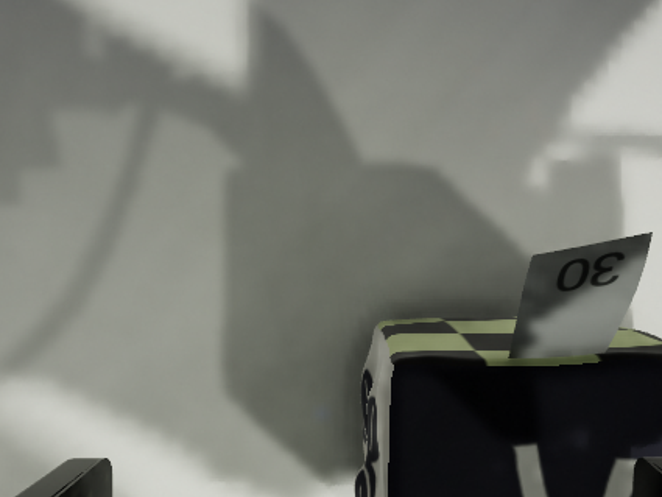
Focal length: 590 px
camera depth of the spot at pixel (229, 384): 20.2 centimeters
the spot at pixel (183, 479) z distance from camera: 20.3 centimeters
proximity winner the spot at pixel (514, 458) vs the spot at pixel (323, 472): The spot at pixel (514, 458)
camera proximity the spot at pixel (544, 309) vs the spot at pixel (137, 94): The spot at pixel (544, 309)
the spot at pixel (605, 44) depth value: 19.6 centimeters
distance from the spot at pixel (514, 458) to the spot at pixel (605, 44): 14.9 centimeters
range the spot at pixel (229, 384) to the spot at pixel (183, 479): 3.7 centimeters
